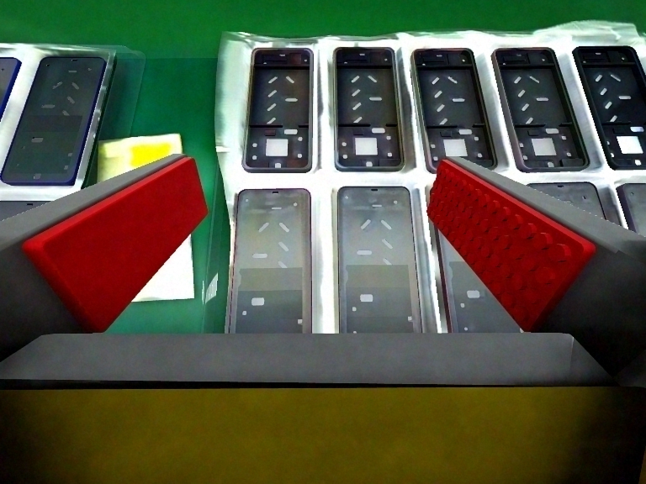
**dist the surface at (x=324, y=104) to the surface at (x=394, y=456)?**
0.306 m

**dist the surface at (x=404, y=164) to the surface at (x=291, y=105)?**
0.145 m

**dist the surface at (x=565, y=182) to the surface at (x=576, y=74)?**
0.142 m

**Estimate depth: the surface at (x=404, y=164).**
0.260 m

